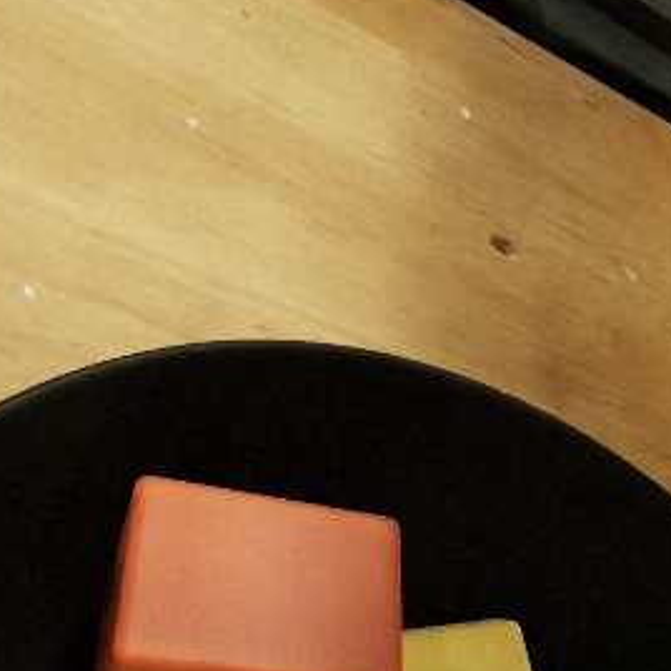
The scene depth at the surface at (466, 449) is 177 mm.
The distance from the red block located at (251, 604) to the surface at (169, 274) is 141 mm.
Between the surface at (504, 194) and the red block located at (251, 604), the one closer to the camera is the red block located at (251, 604).
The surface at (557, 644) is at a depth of 187 mm.
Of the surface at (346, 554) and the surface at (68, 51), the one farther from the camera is the surface at (68, 51).
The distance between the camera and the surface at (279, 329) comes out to 261 mm.
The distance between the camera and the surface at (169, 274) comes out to 257 mm.
